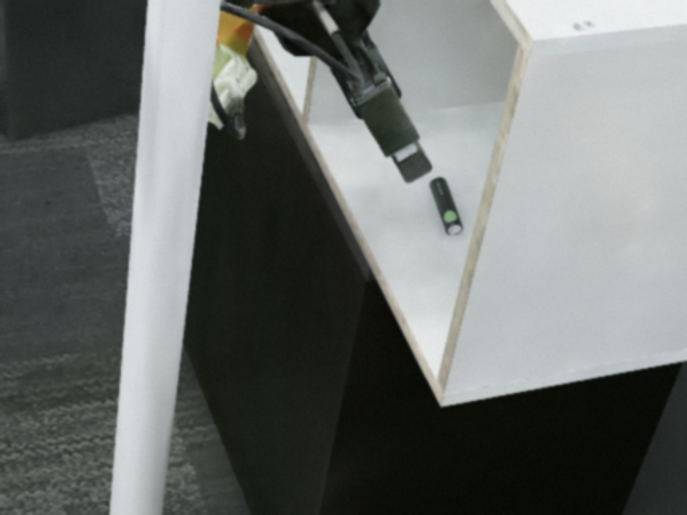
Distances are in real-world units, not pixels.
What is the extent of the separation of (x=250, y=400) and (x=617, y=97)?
2.303 ft

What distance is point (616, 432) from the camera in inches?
59.95

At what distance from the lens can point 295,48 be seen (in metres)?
1.091

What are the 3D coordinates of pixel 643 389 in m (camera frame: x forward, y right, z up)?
(1.489, 0.271, -0.120)

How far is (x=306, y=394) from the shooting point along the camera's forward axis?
1.430 m

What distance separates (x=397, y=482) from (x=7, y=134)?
0.808 meters

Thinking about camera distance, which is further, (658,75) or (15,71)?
(15,71)

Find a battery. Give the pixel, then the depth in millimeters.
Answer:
[442,192], 1265 millimeters

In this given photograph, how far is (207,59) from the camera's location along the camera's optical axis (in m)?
0.768

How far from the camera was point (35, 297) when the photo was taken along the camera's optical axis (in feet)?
6.020

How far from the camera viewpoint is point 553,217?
1043 mm

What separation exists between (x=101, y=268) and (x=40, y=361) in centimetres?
15.9

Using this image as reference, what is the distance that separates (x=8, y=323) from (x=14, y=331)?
0.014 meters

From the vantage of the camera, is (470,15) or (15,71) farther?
(15,71)

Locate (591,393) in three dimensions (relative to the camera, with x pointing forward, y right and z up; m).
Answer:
(1.464, 0.220, -0.121)

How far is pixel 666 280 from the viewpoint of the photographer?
1130 mm

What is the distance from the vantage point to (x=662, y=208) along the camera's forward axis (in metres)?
1.074

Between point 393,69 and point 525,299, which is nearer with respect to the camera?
point 525,299
